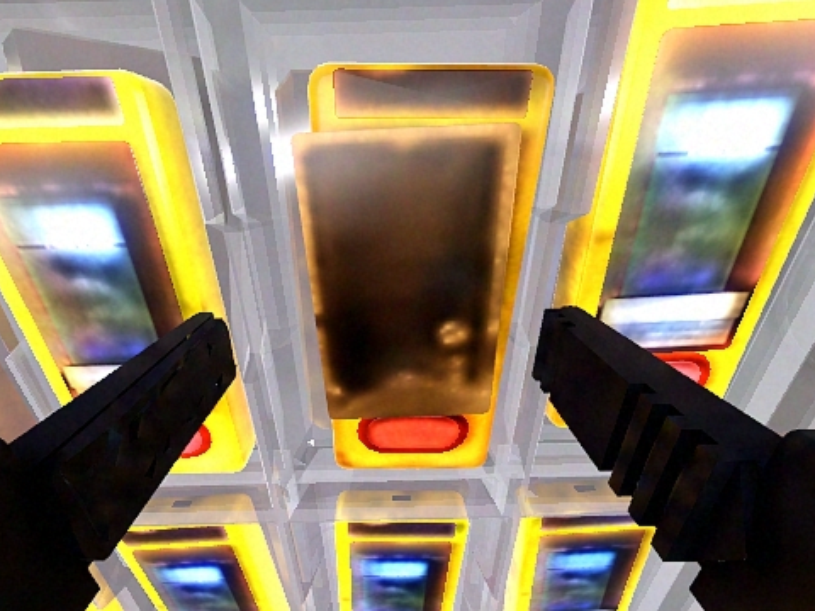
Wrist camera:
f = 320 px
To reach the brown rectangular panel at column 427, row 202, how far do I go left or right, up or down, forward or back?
0.4 inches to the right / 1.0 inches up / 1.1 inches forward
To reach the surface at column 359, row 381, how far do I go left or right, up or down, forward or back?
0.3 inches to the left / 1.1 inches down / 1.0 inches forward
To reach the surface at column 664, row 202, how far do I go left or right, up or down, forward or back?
2.9 inches to the right / 1.0 inches up / 1.2 inches forward
